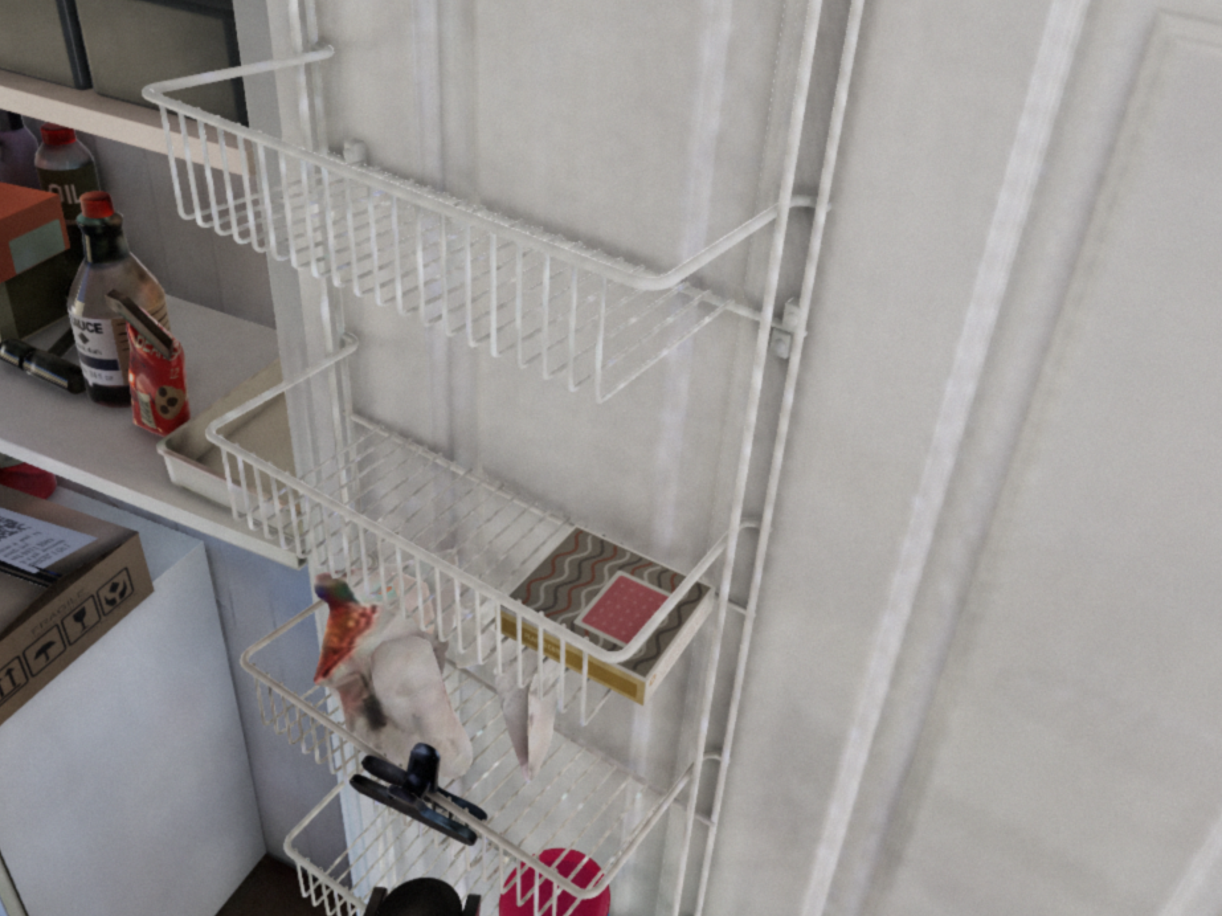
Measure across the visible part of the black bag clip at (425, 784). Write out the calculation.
True size: about 8.1 cm
Edges: (366, 755), (486, 814)
Size in pixels = sqrt((486 - 366)^2 + (814 - 755)^2) = 134 px
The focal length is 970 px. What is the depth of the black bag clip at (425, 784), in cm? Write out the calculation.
Distance from the camera = focal length * true size / size in pixels = 970 * 8.1 / 134 = 58.6 cm
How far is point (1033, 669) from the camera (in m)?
0.480
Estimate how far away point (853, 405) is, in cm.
46.6
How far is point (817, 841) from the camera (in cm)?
60.9
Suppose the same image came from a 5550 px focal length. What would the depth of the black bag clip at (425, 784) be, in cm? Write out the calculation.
Distance from the camera = focal length * true size / size in pixels = 5550 * 8.1 / 134 = 335.5 cm
